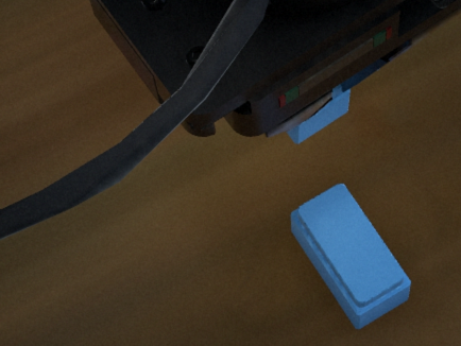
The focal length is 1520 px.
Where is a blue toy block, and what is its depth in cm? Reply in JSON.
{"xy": [336, 211], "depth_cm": 47.3}
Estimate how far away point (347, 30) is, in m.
0.359
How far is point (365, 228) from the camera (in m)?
0.471
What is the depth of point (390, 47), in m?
0.379
